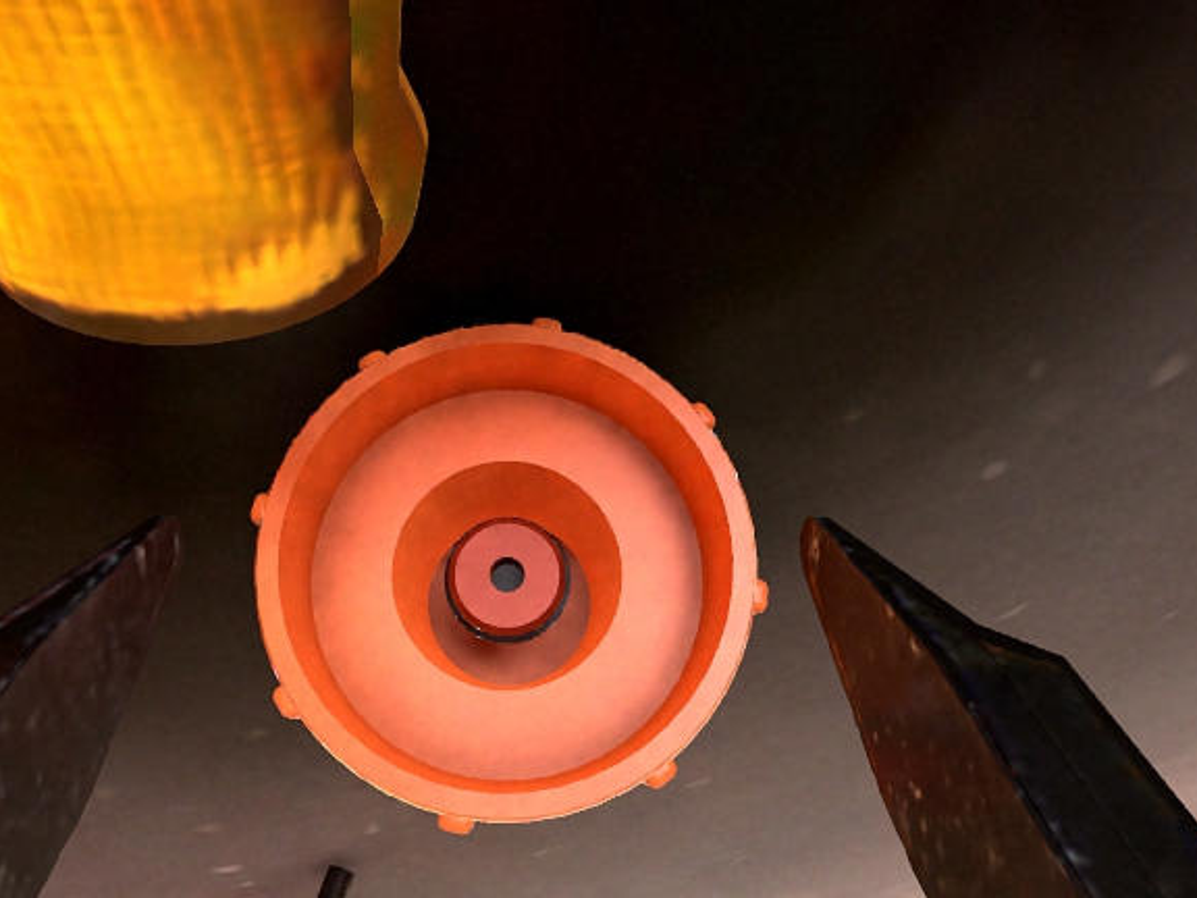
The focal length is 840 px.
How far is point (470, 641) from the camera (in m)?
0.14
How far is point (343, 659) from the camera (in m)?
0.11
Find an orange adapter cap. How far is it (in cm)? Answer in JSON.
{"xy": [545, 580], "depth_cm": 11.8}
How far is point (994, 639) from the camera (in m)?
0.08
